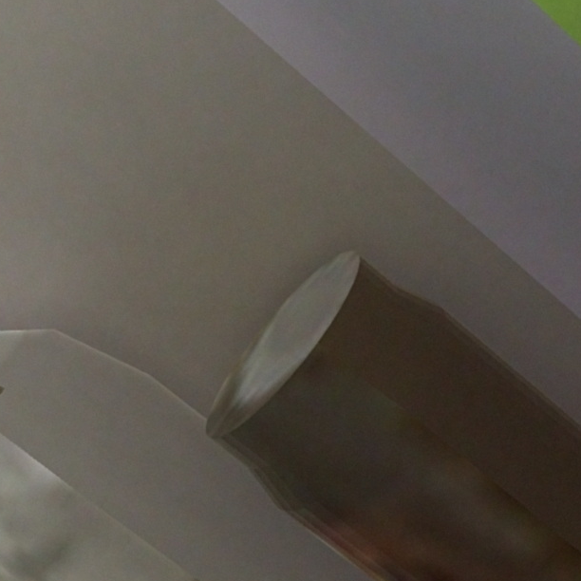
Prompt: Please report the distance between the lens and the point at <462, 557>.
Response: 226 mm

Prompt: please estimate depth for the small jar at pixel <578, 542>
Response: 230 mm

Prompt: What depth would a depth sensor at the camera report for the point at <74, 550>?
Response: 256 mm

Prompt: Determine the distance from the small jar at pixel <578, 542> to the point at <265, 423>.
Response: 93 mm

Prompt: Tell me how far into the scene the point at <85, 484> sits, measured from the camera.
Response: 255 mm

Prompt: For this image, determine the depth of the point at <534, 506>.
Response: 226 mm

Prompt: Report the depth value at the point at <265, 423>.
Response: 220 mm

